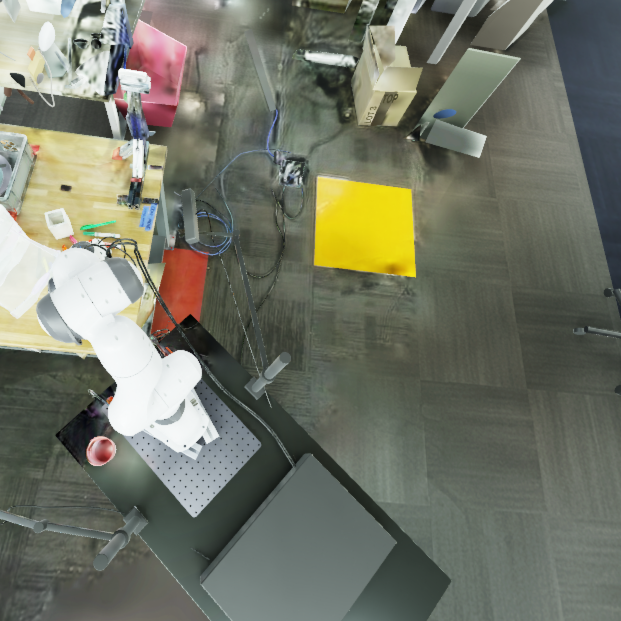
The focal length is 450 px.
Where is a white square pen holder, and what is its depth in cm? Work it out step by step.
Position in the image: (55, 222)
Edge pixels: (54, 210), (63, 237)
Span in the image = sqrt((63 - 54)**2 + (237 - 210)**2) = 28 px
Actual span ~ 10.9 cm
Depth = focal length * actual span / span in the image = 450 * 10.9 / 28 = 175.2 cm
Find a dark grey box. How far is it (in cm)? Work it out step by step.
Position in the image: (314, 530)
Edge pixels: (247, 521), (349, 609)
Span in the image = sqrt((349 - 247)**2 + (609 - 521)**2) = 135 px
Actual span ~ 37.0 cm
Depth = focal length * actual span / span in the image = 450 * 37.0 / 135 = 123.3 cm
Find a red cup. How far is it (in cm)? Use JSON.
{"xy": [100, 447], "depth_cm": 144.0}
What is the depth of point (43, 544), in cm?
198.2
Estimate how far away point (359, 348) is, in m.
2.459
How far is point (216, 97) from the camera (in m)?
2.997
